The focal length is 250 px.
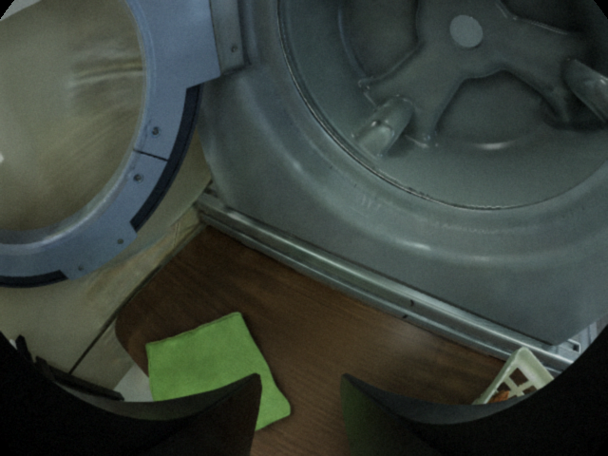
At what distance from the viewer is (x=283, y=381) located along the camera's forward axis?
17.6 centimetres

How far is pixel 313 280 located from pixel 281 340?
0.066 m

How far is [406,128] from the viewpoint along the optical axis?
205mm

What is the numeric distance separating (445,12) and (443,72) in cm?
5.1

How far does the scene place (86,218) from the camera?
0.123 meters

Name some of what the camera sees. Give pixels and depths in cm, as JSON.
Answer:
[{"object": "white plastic basket", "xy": [541, 379], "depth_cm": 10.2}, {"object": "washing machine", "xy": [496, 272], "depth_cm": 12.9}]

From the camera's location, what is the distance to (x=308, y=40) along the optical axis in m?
0.155

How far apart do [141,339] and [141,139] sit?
0.609ft

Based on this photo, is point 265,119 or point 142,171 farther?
point 265,119

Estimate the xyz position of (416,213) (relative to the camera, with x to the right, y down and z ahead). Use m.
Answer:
(0.081, -0.011, 0.171)

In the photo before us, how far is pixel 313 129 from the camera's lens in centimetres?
17.3

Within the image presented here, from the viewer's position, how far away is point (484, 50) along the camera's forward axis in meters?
0.123

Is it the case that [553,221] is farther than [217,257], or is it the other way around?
[217,257]

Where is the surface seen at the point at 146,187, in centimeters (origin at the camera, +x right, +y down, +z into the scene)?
(-10.4, -2.7, 14.4)

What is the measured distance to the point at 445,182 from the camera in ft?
0.559

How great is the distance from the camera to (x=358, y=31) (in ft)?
0.578

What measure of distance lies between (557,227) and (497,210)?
1.78 inches

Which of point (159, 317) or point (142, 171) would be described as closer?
point (142, 171)
